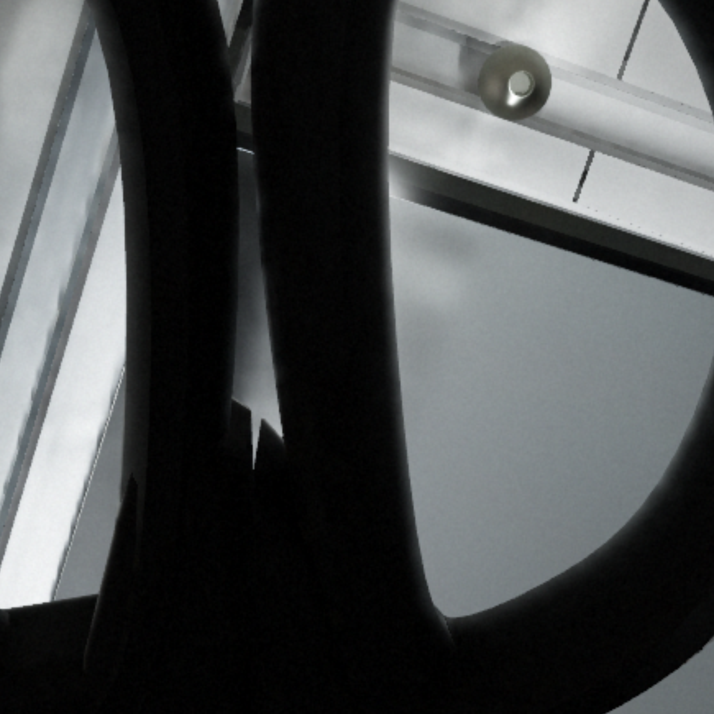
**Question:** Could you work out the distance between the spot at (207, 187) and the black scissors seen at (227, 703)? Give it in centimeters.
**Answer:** 3.4 cm

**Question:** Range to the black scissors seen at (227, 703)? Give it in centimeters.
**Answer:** 8.0 cm

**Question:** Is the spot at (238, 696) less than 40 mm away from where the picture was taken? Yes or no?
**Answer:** no

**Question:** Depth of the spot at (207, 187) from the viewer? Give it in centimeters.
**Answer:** 6.5 cm

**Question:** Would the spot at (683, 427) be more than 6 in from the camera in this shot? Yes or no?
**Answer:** yes

